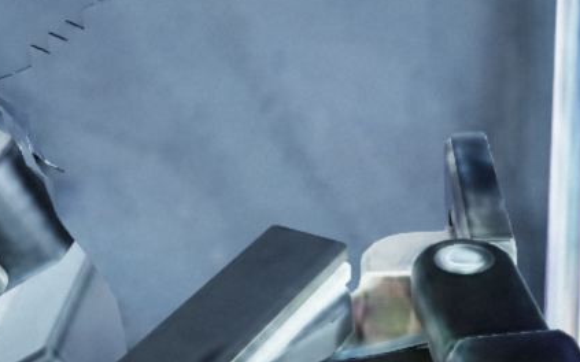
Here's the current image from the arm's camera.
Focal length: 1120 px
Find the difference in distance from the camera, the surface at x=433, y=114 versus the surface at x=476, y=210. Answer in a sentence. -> The distance from the camera to the surface at x=433, y=114 minus the distance to the surface at x=476, y=210 comes out to 5.8 cm.
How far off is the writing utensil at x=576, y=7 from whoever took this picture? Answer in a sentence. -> The distance from the camera to the writing utensil at x=576, y=7 comes out to 17.6 cm.
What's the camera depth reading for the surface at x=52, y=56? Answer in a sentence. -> The surface at x=52, y=56 sits 19.3 cm from the camera.
